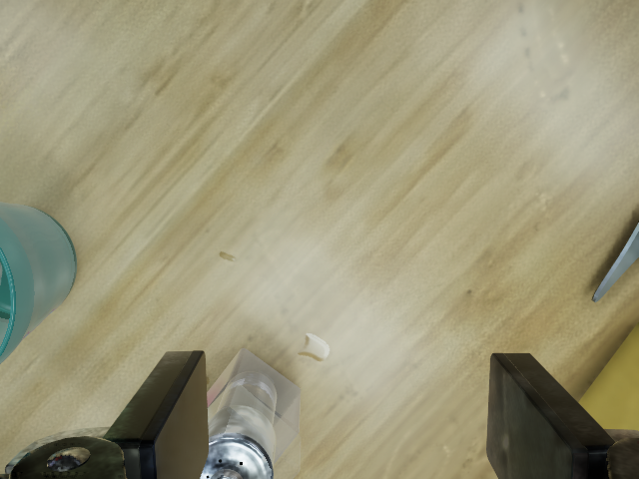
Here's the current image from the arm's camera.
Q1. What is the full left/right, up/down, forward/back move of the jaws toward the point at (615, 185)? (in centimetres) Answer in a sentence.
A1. The three-part move needed to put the fingertips on the point at (615, 185) is 13.8 centimeters right, 2.9 centimeters up and 17.7 centimeters forward.

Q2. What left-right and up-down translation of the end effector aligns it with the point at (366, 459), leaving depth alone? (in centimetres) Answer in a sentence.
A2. In the plane at right angles to the fingers, the tool must move to align with the point at (366, 459) by 1.9 centimeters right and 10.8 centimeters down.

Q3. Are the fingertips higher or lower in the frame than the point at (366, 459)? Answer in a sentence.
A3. The fingertips are higher in the frame.

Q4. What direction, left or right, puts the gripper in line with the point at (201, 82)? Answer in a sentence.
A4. The lateral correction needed for the point at (201, 82) is to the left.

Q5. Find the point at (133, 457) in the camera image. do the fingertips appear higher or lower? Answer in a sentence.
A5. In the camera image, the fingertips appear higher than the point at (133, 457).

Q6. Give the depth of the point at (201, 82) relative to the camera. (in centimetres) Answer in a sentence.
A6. From where the picture was taken, the point at (201, 82) is about 27.9 centimeters away.

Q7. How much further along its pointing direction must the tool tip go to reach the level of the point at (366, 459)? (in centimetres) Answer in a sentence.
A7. The axial distance from the jaws to the point at (366, 459) is 16.9 centimeters.

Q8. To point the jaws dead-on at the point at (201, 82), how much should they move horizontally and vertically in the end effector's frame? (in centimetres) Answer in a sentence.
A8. It's 6.1 centimeters left and 7.8 centimeters up in the gripper's frame.

